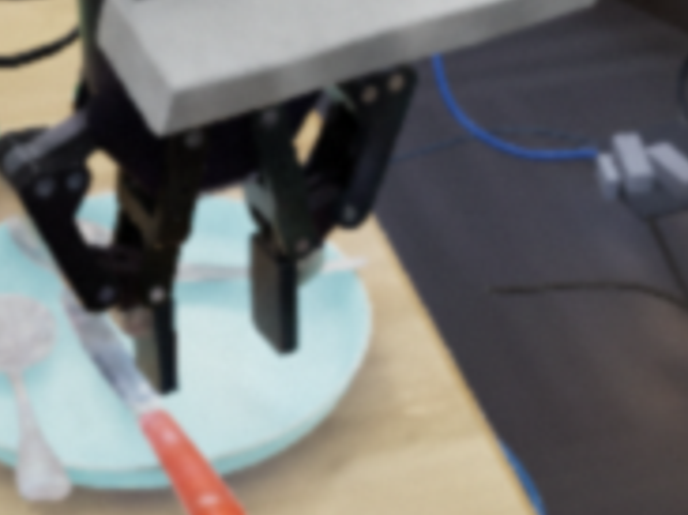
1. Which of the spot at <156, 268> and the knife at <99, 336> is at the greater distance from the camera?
The knife at <99, 336> is further.
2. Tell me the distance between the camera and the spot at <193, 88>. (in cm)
51.0 cm, roughly.
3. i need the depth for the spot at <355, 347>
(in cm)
Approximately 84.3 cm.
